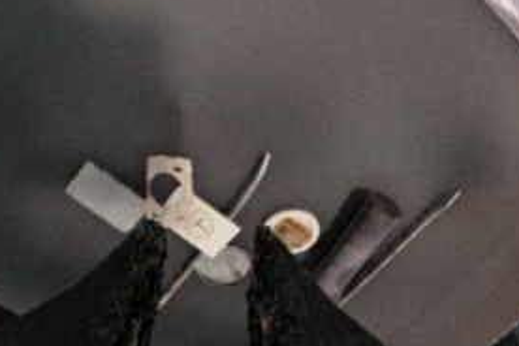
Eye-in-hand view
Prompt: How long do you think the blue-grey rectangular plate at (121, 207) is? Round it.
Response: About 3 cm.

